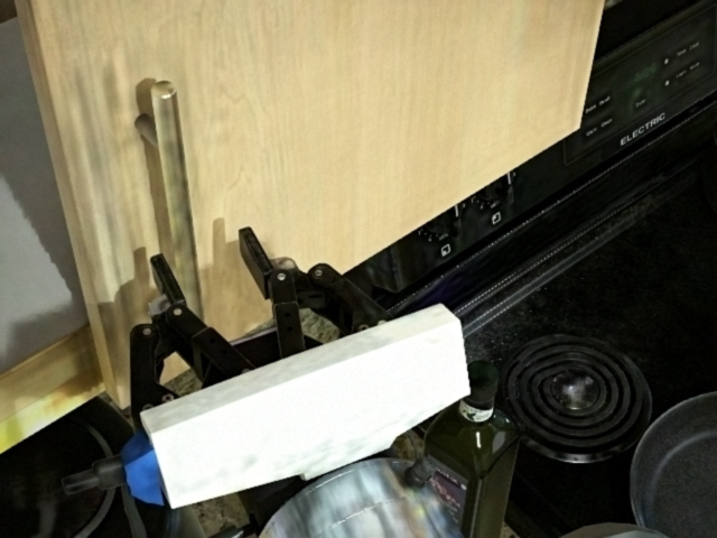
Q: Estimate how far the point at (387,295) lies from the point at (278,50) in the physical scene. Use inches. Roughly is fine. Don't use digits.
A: thirty inches
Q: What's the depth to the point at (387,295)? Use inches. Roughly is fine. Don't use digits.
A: fifty-six inches
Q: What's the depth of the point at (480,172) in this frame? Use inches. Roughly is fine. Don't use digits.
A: thirty-six inches
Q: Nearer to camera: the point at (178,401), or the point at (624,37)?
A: the point at (178,401)
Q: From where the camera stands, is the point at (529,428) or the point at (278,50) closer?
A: the point at (278,50)
